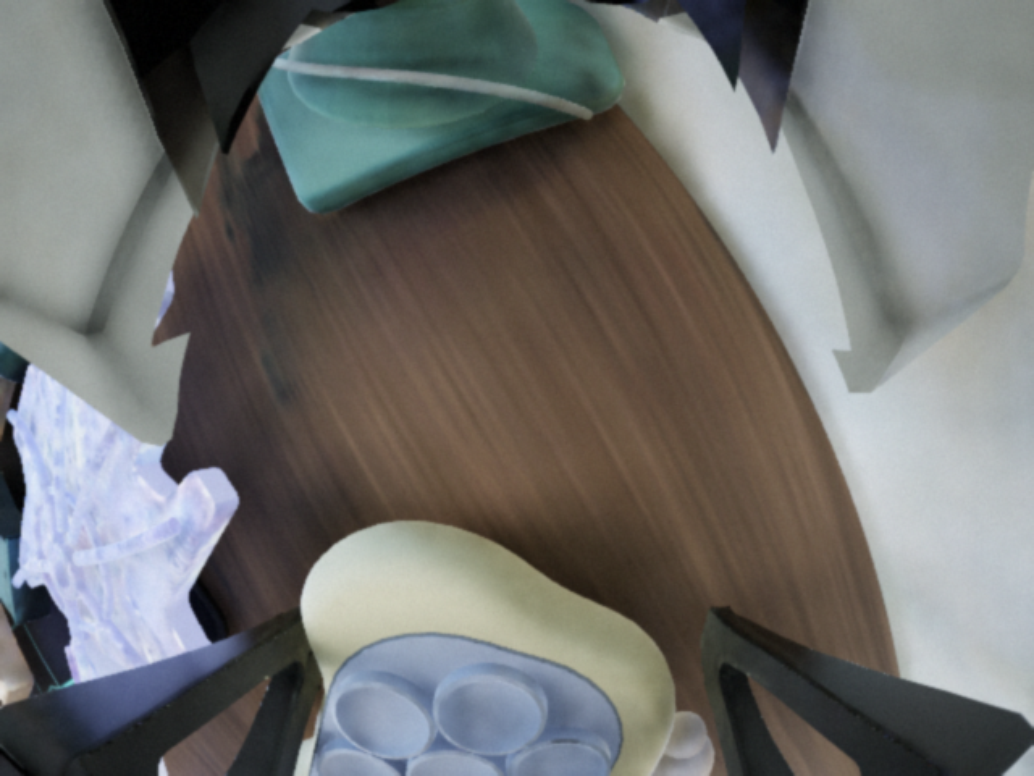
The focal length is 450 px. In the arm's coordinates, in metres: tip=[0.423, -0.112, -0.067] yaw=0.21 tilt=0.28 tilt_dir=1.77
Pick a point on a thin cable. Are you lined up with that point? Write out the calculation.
Thin cable: pixel (323, 70)
Going straight down, the gripper lands at: (511, 620)
Error right in the image ≈ -0.047 m
Error up in the image ≈ 0.137 m
Image right, in the arm's axes = (cos(yaw), sin(yaw)) = (cos(0.21), sin(0.21)) = (0.978, 0.208)
Image up, in the arm's axes = (-sin(yaw), cos(yaw)) = (-0.208, 0.978)
Move = error right * image right + error up * image up = -0.047 * (0.978, 0.208) + 0.137 * (-0.208, 0.978) = (-0.074, 0.124) m
Goal = tip + move = (0.423, -0.112) + (-0.074, 0.124) = (0.349, 0.012) m
Distance to move = sqrt((-0.074)^2 + 0.124^2) = 0.144 m
Lined up (within 0.02 m)? 0.144 >= 0.02, so no
